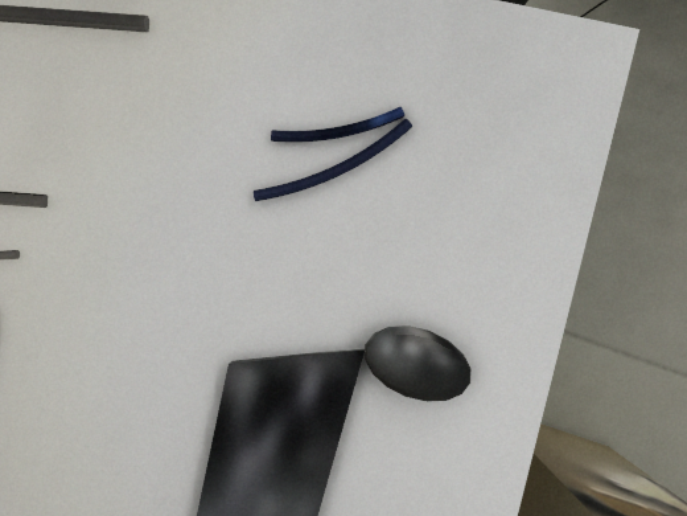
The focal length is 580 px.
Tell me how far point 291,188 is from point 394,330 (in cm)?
15.1

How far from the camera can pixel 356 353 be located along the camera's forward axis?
50.2 cm

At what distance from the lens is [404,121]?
1.661 feet

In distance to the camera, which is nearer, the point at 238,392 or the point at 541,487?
the point at 238,392

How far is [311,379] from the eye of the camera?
50.2 centimetres

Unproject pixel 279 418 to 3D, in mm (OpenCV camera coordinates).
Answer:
(-55, 139, 503)

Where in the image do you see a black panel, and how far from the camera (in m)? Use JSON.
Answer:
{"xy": [303, 425], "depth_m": 0.502}

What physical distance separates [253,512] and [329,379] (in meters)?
0.133

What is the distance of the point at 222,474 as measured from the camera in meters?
0.503

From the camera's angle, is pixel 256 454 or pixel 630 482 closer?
pixel 256 454

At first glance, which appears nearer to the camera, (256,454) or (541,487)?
(256,454)

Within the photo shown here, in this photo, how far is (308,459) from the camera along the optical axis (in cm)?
50.2

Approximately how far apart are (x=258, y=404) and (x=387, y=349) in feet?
0.404

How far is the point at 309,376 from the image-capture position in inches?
19.77

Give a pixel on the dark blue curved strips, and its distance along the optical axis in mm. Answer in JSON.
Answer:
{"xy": [382, 143], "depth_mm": 506}

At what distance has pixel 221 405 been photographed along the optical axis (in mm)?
503

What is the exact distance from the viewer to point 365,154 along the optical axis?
50.6 centimetres

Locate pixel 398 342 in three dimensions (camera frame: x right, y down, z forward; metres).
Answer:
(0.046, 0.070, 0.482)

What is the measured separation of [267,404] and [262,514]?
9.5cm
